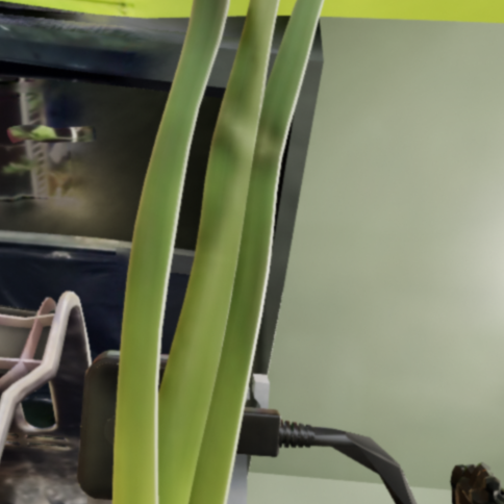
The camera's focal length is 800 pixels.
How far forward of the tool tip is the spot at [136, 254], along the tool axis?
6.4 centimeters
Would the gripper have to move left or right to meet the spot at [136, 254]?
left
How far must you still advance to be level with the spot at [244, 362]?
6.4 centimeters
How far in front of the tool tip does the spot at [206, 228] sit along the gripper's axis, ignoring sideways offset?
7.8 centimeters
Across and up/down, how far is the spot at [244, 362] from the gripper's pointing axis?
0.9 centimeters right; 2.0 centimeters down
